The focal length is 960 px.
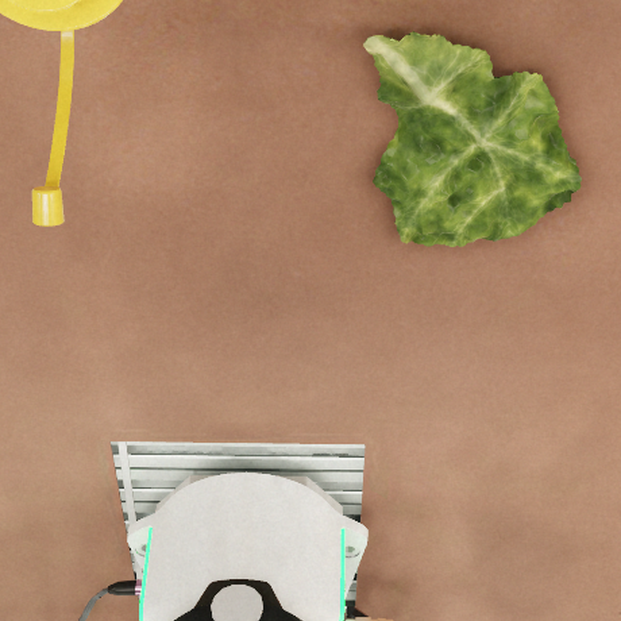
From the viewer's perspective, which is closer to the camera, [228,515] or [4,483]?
[228,515]

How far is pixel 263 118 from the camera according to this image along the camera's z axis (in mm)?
561

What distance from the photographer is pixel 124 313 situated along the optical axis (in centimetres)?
65.5

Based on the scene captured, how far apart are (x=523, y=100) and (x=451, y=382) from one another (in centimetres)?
23.4

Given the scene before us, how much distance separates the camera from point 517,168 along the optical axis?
0.565m

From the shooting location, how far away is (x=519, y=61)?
53.6 centimetres

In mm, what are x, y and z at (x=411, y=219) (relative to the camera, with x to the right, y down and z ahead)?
(62, -57, 589)

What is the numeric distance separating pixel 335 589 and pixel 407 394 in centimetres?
15.0

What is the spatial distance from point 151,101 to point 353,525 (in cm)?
36.7

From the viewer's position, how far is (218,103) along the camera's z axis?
556 millimetres

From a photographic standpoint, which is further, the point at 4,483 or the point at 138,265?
the point at 4,483

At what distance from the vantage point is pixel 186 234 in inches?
24.16

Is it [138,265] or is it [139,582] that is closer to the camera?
[138,265]

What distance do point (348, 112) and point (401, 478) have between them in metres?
0.325

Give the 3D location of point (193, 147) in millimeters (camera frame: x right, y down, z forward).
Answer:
(-70, -97, 574)

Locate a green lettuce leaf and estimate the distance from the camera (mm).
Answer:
(481, 155), 563 mm

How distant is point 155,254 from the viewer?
62.4 cm

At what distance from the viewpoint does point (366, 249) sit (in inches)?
24.39
